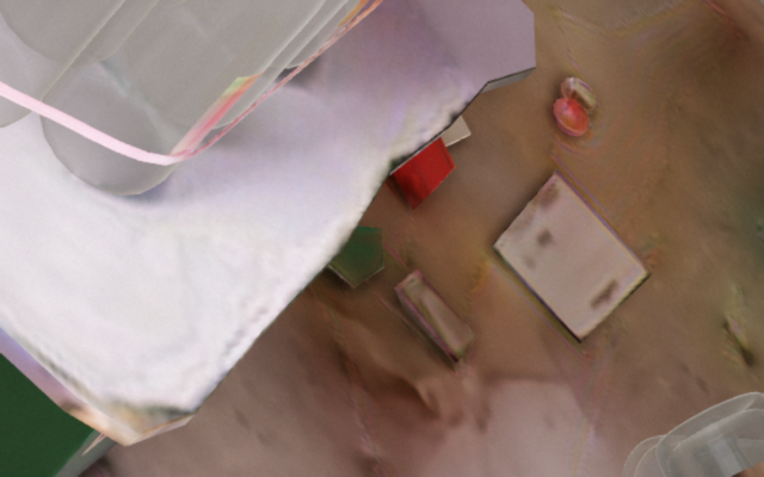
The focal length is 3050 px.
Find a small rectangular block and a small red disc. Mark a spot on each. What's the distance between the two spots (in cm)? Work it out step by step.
Small rectangular block: at (455, 345), depth ≈ 189.3 cm
Small red disc: at (562, 112), depth ≈ 208.3 cm
Difference across the image ≈ 17.1 cm
Depth difference = 208.3 − 189.3 = 19.0 cm
Straight-line distance = √(difference across the image² + depth difference²) = √(17.1² + 19.0²) = 25.6 cm
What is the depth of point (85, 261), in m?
1.389
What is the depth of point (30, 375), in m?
1.346
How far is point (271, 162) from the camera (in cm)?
149.2
